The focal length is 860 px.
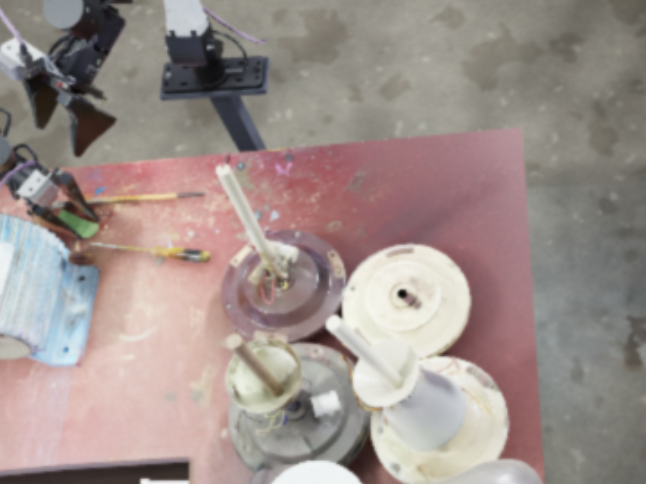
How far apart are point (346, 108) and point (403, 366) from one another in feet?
6.149

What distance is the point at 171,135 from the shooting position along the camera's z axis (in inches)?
118.52

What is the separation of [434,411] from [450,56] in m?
1.987

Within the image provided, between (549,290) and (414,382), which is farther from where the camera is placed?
(549,290)

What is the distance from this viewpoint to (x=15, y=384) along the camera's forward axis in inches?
59.88

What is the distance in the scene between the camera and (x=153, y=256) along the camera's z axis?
5.169ft

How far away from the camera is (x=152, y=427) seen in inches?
56.48

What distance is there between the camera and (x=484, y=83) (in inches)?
112.17

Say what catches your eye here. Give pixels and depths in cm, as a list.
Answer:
- blue electric motor housing [13,303]: 138.5 cm

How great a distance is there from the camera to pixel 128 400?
1464 mm

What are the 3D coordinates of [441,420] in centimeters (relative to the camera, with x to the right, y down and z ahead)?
(16.4, 24.6, 116.8)

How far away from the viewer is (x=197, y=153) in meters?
2.957

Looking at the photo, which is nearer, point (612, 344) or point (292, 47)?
point (612, 344)

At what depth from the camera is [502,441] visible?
4.030ft

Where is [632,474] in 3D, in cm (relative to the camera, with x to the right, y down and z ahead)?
(83.0, 62.4, 221.3)

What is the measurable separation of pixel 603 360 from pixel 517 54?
1106 millimetres

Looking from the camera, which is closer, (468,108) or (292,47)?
(468,108)

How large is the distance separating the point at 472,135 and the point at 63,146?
75.48 inches
